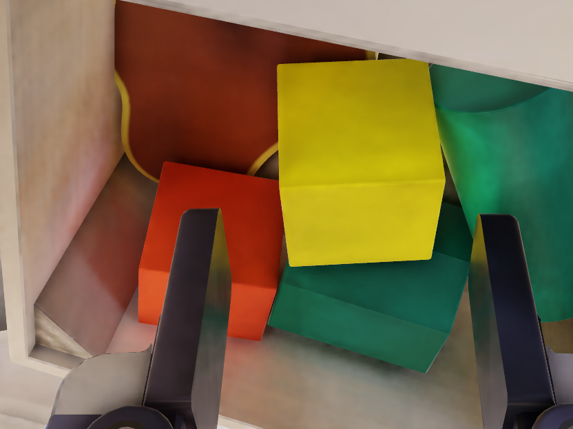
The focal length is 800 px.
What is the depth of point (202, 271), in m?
0.121
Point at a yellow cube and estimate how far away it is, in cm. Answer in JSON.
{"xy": [368, 197], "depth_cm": 14.2}
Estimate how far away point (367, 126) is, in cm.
14.6
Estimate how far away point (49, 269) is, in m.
0.170
